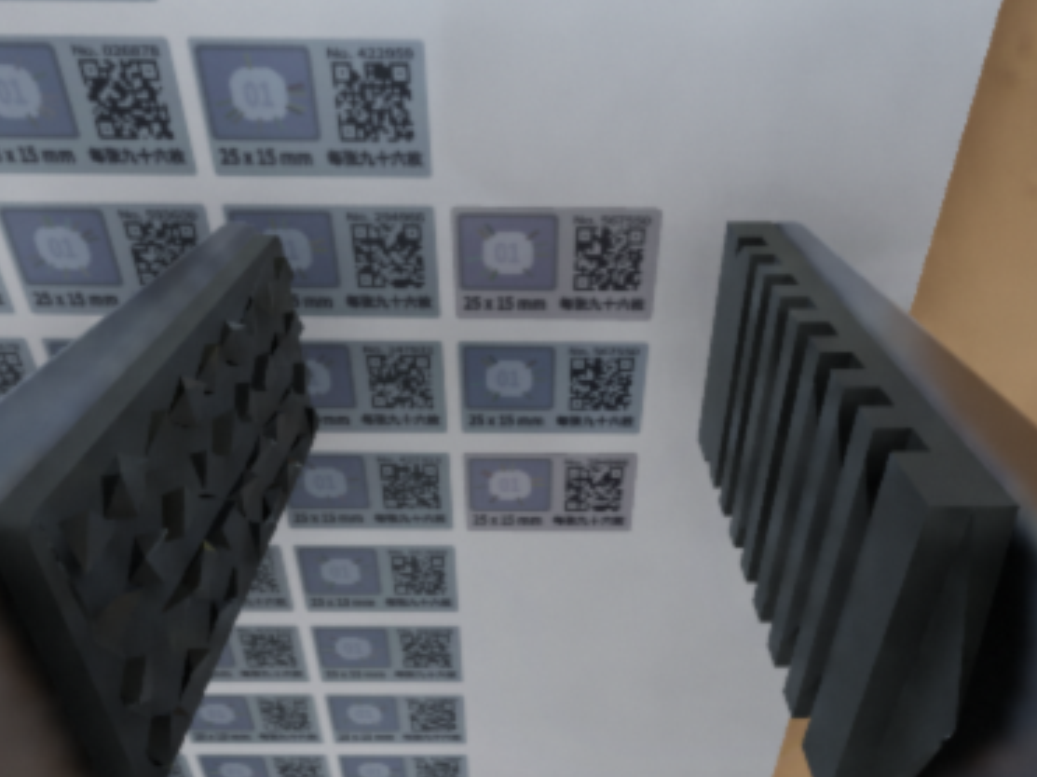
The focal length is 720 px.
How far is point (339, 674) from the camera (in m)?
0.128
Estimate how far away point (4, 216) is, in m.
0.086
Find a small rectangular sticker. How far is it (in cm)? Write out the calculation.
Location: (521, 272)
Edges: (452, 264), (656, 264)
Apparent size = 656 − 452 = 204 px
Physical size ≈ 2.5 cm
Distance = focal length × physical size / apparent size = 720 × 2.5 / 204 = 8.8 cm
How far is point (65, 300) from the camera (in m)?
0.092
